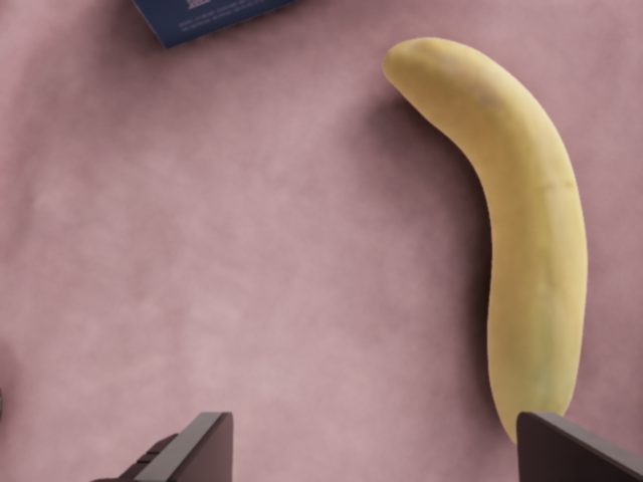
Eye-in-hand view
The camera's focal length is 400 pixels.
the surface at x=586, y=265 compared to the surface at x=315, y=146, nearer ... The surface at x=586, y=265
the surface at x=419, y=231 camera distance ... 8in
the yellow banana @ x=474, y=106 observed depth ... 7in
